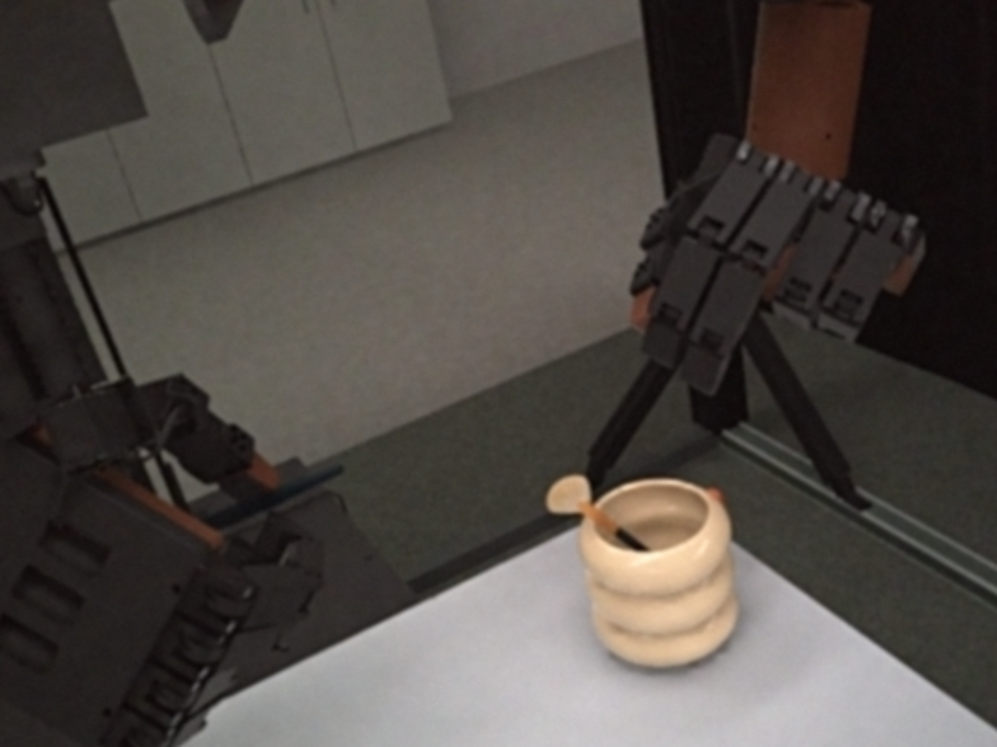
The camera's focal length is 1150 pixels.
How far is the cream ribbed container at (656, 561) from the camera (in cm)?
82.7
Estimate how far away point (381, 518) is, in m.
2.182
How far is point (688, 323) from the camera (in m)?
0.696
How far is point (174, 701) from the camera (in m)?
0.588
